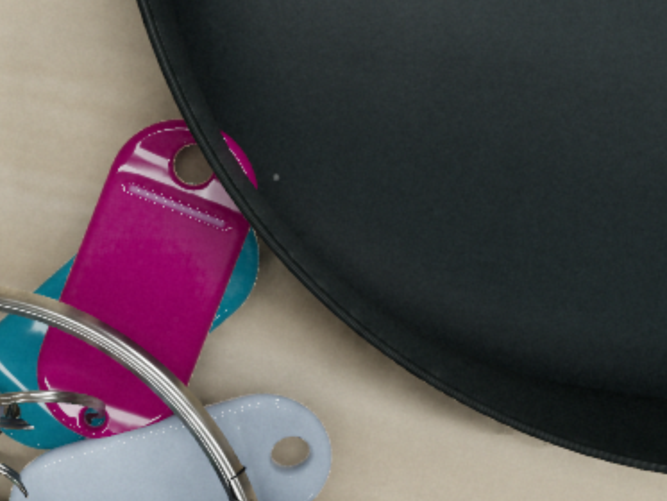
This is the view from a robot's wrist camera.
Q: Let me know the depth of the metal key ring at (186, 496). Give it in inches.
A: 4.5in
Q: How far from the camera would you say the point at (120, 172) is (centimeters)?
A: 10.9cm
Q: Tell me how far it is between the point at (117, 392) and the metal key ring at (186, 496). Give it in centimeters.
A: 1.9cm
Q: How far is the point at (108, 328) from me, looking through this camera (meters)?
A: 0.105m
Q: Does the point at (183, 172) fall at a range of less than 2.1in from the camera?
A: nope
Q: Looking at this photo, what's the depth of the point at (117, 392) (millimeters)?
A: 111mm
